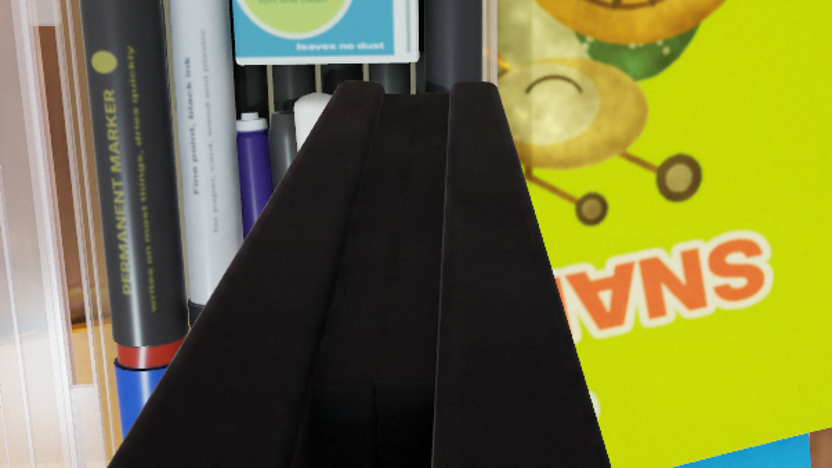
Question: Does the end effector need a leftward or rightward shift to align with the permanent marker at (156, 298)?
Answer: left

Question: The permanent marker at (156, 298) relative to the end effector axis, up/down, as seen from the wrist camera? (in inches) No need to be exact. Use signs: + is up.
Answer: -2

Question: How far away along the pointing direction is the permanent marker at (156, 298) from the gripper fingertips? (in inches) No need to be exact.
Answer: 3

